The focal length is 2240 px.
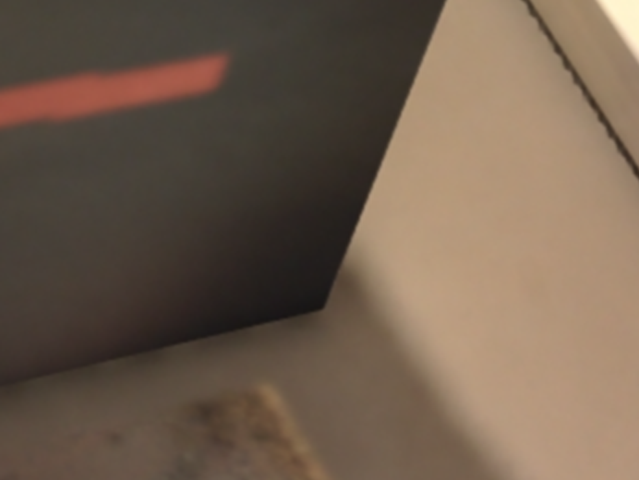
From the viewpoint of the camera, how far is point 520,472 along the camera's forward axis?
1.121 ft

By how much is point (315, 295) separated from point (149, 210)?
45 millimetres

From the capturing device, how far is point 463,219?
38.1 centimetres

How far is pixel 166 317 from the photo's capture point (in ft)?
1.115

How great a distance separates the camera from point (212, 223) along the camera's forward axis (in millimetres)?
327

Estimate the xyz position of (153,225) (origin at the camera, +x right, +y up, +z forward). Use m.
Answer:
(-0.024, 0.002, 0.320)

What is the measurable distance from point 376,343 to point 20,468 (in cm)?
6.3

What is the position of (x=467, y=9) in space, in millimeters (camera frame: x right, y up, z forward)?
(28, 43, 424)

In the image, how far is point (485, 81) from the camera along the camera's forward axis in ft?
1.342

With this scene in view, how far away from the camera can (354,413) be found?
0.344 metres

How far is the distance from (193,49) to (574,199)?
0.114 m

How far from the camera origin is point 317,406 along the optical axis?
0.343m

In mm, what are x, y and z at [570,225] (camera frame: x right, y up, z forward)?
(43, 2, 385)

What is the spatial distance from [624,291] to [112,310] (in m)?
0.092

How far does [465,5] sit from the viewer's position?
16.73 inches

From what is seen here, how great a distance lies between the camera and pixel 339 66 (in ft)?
1.024
